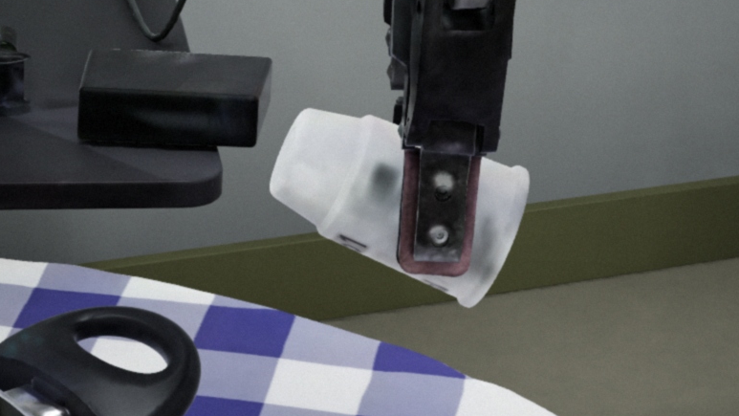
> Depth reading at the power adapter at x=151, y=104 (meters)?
1.30 metres.
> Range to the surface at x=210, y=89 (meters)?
1.31 metres.
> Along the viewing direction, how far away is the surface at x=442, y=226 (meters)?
0.72 metres.
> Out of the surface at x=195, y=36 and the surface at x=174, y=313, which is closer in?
The surface at x=174, y=313.
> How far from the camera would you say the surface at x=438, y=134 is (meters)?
0.70 metres.
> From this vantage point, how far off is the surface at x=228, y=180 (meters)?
2.74 metres.
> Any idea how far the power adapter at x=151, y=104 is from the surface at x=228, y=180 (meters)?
1.44 metres.
